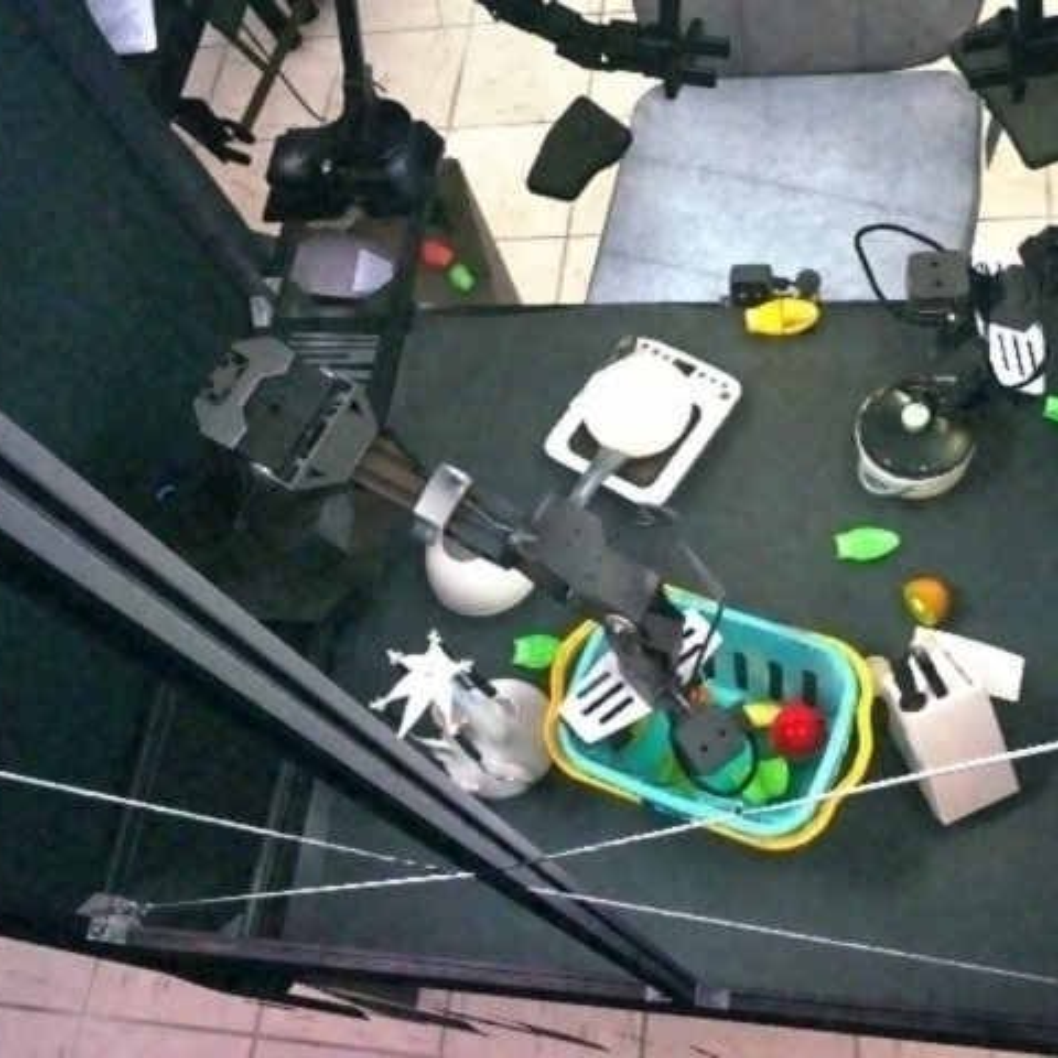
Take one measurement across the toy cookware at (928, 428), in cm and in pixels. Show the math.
Actual size ≈ 11.3 cm
Edges: (857, 428), (975, 428)
Size in pixels = 975 - 857 = 118 px
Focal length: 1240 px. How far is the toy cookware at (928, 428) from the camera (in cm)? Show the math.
Distance = focal length · actual size / size in pixels = 1240 · 11.3 / 118 = 118.7 cm
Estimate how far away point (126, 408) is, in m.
1.362
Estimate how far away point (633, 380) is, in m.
1.355
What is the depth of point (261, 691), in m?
0.325
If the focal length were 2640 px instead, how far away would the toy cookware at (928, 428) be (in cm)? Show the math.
Distance = focal length · actual size / size in pixels = 2640 · 11.3 / 118 = 252.8 cm
